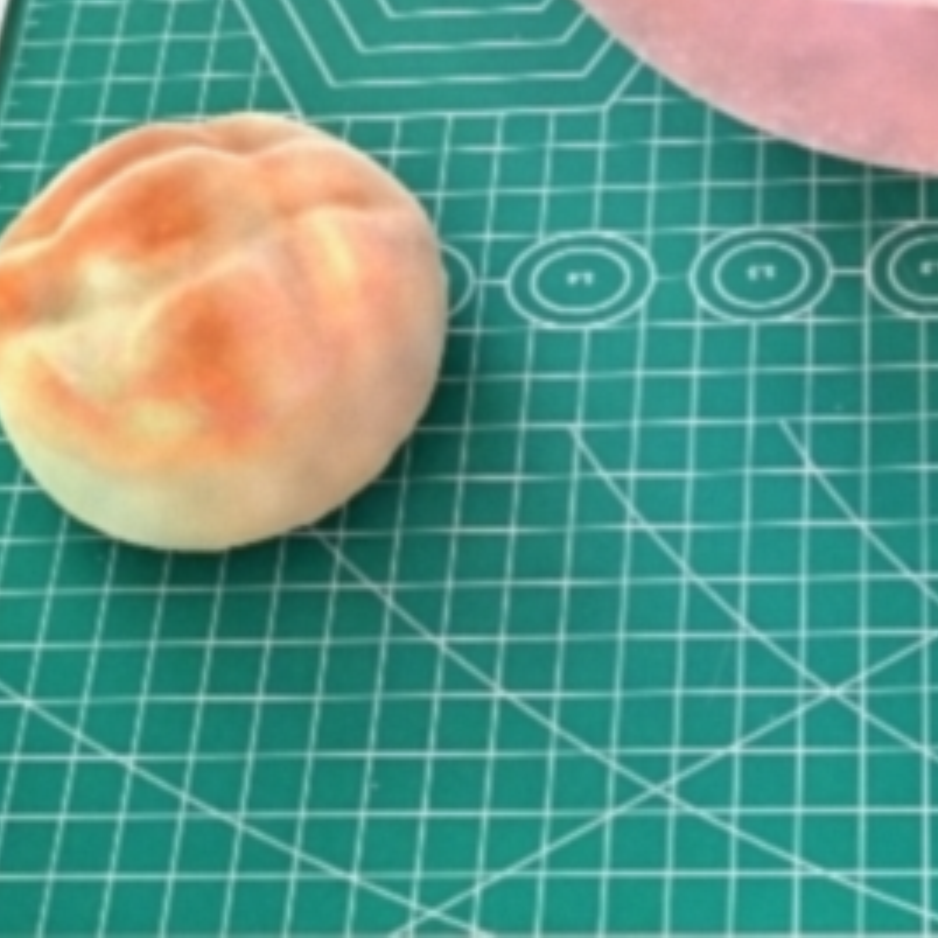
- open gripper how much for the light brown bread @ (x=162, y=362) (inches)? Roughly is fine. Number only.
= 3
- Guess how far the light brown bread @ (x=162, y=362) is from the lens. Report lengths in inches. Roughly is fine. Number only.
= 17
